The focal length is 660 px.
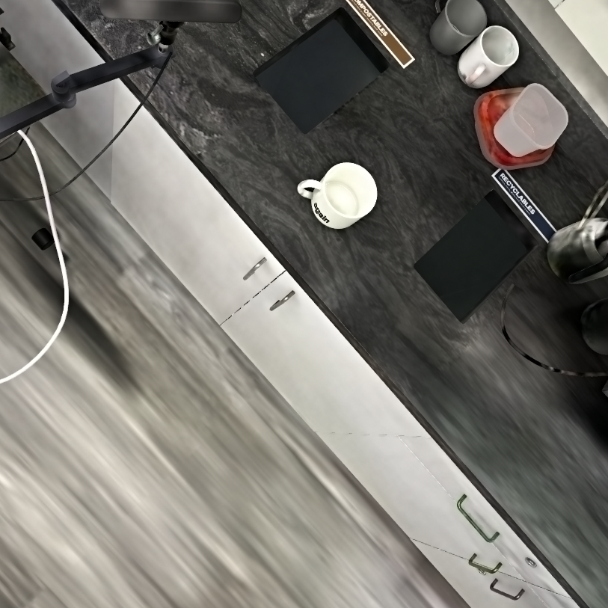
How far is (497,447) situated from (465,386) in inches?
4.91

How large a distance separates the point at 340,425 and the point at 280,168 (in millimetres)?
724

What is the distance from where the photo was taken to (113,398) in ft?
6.03

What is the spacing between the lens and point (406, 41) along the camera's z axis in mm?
1275

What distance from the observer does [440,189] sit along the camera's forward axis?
1241mm

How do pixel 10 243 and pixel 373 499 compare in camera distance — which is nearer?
pixel 10 243

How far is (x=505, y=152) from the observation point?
48.64 inches

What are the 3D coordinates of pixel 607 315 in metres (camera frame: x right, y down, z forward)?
(0.554, 0.022, 1.207)

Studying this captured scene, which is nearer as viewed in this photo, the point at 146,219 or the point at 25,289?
the point at 146,219

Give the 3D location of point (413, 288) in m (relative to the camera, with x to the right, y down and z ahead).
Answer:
(0.197, -0.028, 1.188)

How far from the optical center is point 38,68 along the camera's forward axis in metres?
1.48

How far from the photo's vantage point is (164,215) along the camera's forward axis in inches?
59.41

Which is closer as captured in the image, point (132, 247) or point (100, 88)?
point (100, 88)

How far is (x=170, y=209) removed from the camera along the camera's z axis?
1.45 metres

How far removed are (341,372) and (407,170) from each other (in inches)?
16.55

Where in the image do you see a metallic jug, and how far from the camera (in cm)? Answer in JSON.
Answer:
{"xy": [597, 247], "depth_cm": 117.7}

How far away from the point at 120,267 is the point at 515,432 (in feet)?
3.97

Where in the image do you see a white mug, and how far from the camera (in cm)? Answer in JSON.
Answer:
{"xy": [504, 54], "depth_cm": 127.0}

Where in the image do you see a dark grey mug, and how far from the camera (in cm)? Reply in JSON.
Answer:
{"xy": [459, 18], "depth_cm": 129.1}

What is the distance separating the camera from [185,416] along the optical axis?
1.89 metres
